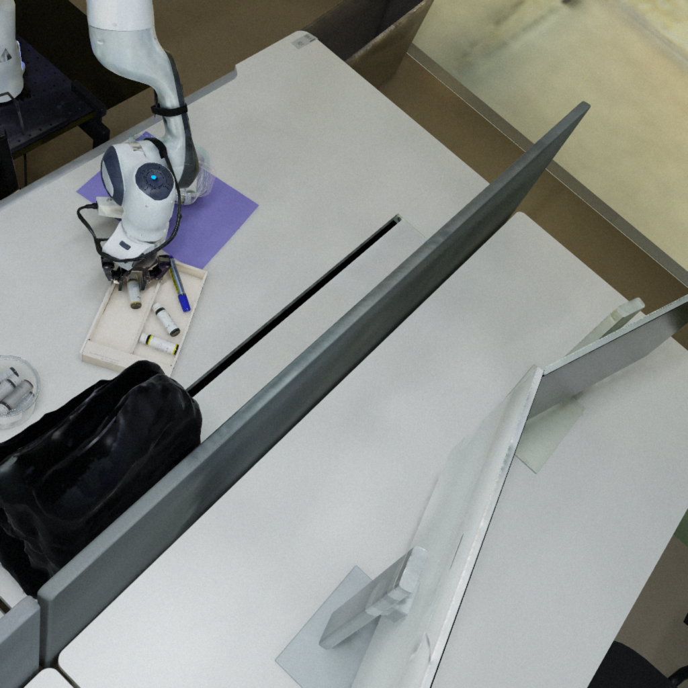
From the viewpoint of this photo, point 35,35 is 2.03m away.
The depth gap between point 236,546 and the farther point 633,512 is 0.31m.
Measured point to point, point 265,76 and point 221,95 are 0.15m apart.
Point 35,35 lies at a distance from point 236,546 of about 1.34m.
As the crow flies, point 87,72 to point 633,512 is 1.65m.
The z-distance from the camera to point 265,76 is 2.23m.
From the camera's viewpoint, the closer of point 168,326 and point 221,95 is point 168,326.
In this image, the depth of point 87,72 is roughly 2.02m.
